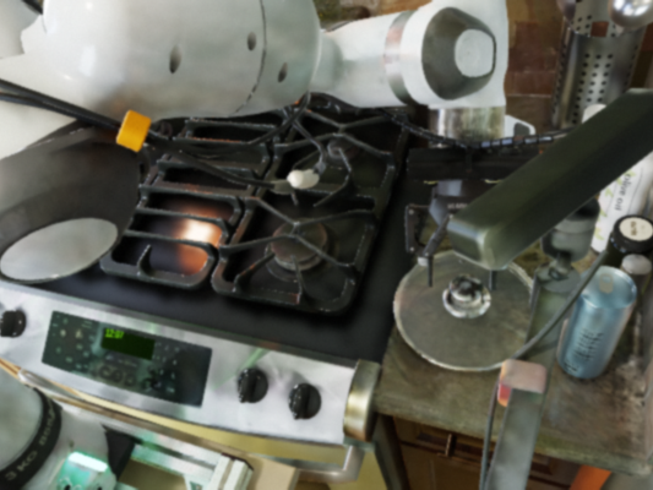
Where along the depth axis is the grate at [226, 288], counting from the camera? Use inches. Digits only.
31.2

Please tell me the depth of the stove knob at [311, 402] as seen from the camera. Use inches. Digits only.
27.4

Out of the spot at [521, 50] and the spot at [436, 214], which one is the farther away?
spot at [521, 50]

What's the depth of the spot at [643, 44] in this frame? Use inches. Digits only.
33.5

